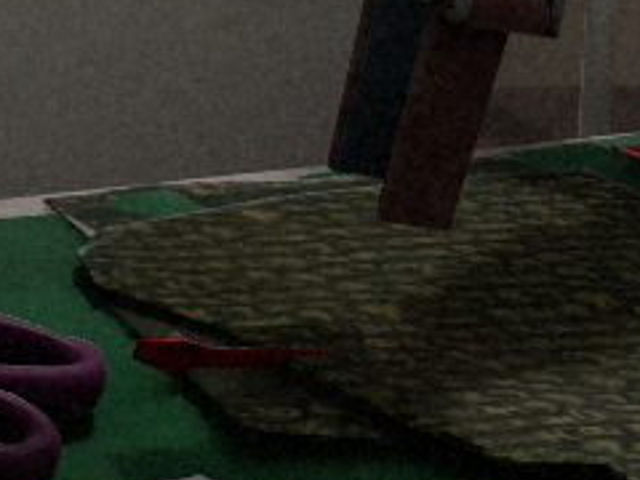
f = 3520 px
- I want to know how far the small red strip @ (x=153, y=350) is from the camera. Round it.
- ~96 cm
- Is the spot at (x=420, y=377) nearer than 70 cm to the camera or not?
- No
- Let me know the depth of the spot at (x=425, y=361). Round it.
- ~99 cm
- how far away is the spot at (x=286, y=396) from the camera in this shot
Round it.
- ~96 cm
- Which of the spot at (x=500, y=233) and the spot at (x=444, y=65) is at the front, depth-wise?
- The spot at (x=444, y=65)
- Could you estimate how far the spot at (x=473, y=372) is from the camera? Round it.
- ~99 cm
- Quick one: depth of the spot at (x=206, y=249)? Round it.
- ~107 cm
